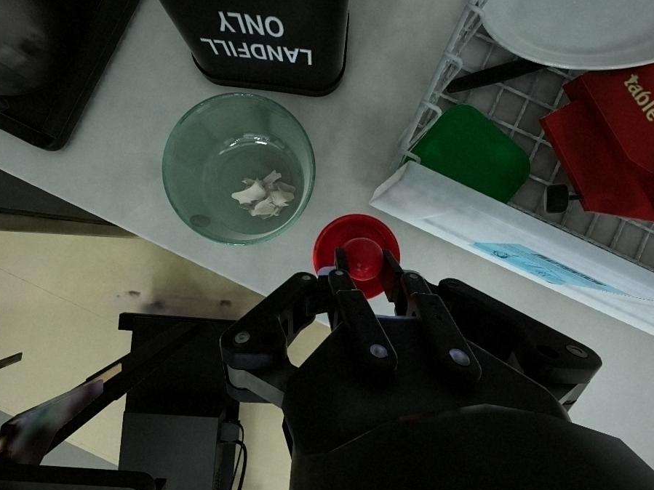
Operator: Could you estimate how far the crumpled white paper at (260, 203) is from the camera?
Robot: roughly 8.7 inches
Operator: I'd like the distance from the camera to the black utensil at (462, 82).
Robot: roughly 11.2 inches
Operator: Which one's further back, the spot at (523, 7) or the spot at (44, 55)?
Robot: the spot at (523, 7)
